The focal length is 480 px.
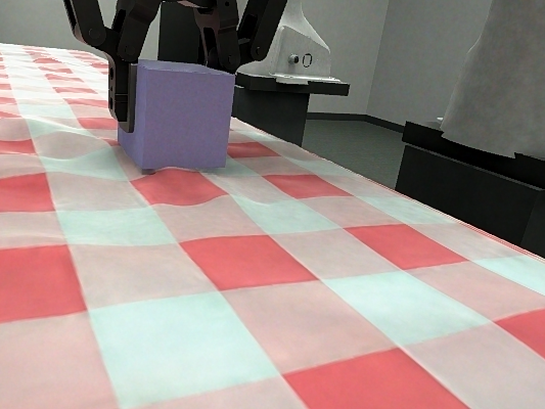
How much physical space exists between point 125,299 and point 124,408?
44 millimetres

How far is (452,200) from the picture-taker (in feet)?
1.47

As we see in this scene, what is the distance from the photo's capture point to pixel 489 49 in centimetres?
42.7

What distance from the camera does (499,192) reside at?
41.0 centimetres

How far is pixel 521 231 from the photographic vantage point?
15.57 inches

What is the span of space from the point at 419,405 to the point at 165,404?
63mm

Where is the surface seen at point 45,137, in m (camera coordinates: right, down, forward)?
(-0.142, -0.042, 0.297)

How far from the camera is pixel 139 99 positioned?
0.25 m

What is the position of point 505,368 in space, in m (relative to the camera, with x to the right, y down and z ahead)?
(0.068, 0.048, 0.144)

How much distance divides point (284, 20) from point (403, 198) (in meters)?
0.57

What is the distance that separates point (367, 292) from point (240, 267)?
0.153 feet

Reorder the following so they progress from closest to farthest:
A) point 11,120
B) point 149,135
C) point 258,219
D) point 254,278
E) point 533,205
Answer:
point 254,278, point 258,219, point 149,135, point 11,120, point 533,205

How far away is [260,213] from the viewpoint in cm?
23.2

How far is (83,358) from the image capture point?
11.9 centimetres

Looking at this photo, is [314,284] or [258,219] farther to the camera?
[258,219]

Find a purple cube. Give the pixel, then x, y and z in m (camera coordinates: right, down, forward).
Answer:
(177, 92), at (-0.050, -0.059, 0.252)

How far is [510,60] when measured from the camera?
40.9 centimetres

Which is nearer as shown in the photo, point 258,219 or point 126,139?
point 258,219
